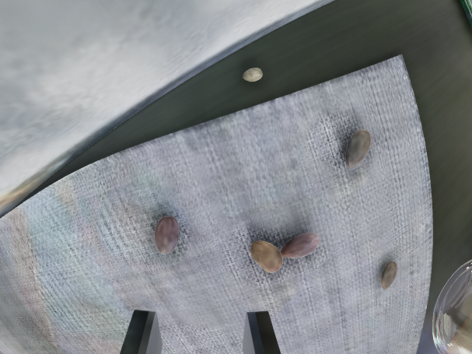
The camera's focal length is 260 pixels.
Tell me how far the end effector's fingertips are from the almond @ (358, 153). Answer in cm. Round it. Digits only.
9
What lateral correction lines the TCP up with the spot at pixel (99, 186)? Answer in cm. Round it. Digits only. Count right as positive.
-5
Is the spot at pixel (235, 155) left or right of the robot hand?
right
If the gripper were to line up with the spot at pixel (330, 19), would it shift left or right?
right
Depth to the spot at pixel (330, 19), please. Answer in cm. Round it. Digits only.
10
